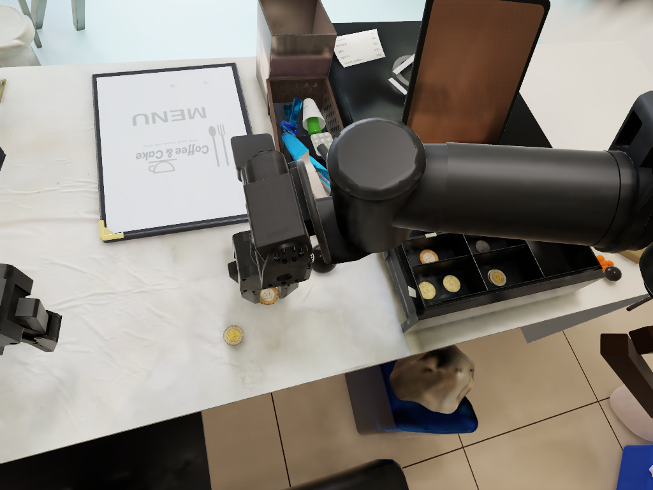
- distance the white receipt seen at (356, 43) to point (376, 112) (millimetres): 137
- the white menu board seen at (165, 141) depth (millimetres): 653
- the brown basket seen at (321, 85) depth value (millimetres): 707
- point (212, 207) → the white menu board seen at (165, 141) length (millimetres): 144
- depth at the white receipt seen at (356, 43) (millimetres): 682
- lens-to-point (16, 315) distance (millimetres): 326
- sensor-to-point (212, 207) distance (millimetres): 615
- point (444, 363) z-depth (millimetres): 618
